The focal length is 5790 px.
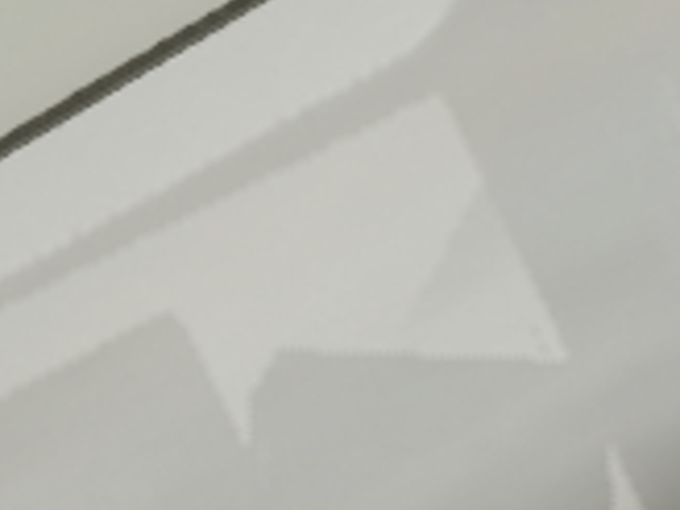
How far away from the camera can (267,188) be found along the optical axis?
2.31 meters

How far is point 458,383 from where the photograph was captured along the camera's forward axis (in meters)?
2.77

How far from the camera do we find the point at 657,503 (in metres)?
3.29

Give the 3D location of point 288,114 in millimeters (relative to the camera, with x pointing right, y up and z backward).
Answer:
(-20, 54, -2235)

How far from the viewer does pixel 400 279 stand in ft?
8.35

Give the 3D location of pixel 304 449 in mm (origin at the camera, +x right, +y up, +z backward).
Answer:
(-17, -92, -2730)

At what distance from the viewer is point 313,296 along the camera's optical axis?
249.3 cm

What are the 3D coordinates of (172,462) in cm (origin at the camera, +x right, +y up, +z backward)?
(-7.6, -9.4, -261.7)

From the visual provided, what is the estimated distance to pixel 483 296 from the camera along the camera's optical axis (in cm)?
265.1

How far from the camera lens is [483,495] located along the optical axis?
3026mm

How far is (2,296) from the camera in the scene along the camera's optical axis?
224.8cm

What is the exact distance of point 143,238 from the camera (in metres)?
2.28
